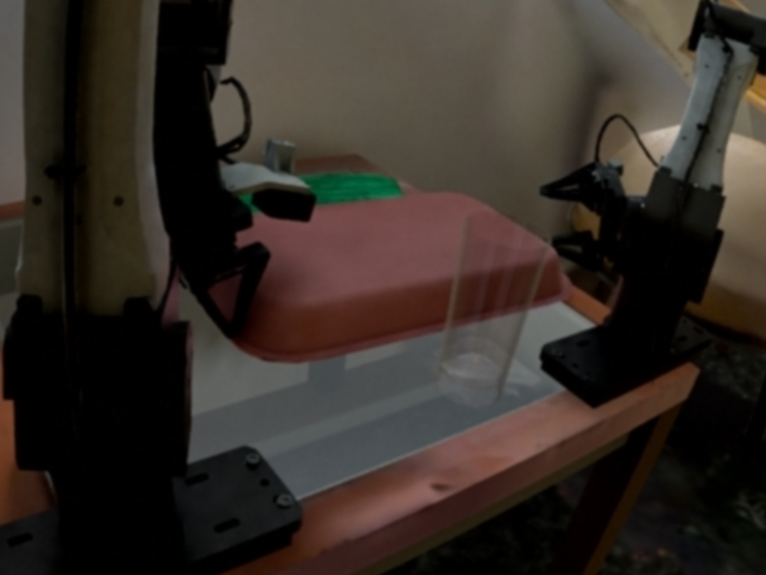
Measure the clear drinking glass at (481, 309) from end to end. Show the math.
Physical span ≈ 14.6 cm
Edge pixels: (452, 399), (513, 214)
Span in the image = √((513 - 452)² + (399 - 214)²) = 195 px
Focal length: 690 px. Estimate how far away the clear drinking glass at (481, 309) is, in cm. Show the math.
Distance = focal length · physical span / span in the image = 690 · 14.6 / 195 = 51.7 cm
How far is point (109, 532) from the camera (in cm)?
30.0
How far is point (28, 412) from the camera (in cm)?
28.3
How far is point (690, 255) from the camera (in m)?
0.542
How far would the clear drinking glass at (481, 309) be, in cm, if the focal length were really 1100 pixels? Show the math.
Distance = focal length · physical span / span in the image = 1100 · 14.6 / 195 = 82.4 cm
